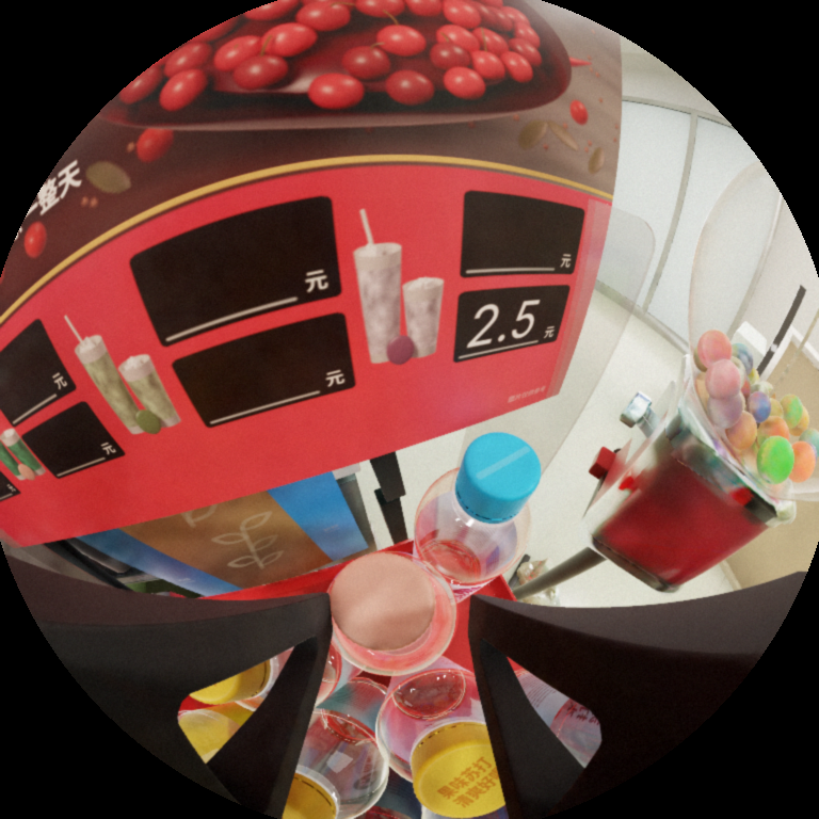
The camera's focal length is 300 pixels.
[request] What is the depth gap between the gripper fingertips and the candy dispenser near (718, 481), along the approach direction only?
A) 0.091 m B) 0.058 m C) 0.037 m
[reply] B) 0.058 m
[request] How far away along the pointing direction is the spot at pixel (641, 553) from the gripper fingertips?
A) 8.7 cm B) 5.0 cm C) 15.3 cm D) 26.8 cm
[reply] C) 15.3 cm
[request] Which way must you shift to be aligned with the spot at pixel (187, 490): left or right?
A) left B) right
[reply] A) left
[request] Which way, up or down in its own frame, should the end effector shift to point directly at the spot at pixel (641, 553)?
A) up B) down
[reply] B) down
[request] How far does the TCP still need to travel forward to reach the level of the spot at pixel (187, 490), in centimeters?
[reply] 0.5 cm
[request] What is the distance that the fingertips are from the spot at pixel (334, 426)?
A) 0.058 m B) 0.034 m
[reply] A) 0.058 m
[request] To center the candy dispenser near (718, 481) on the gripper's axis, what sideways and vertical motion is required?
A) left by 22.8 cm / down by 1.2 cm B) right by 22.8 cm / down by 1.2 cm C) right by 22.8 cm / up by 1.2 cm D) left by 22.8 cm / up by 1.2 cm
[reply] C) right by 22.8 cm / up by 1.2 cm
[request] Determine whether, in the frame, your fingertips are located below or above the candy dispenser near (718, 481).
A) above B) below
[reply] B) below
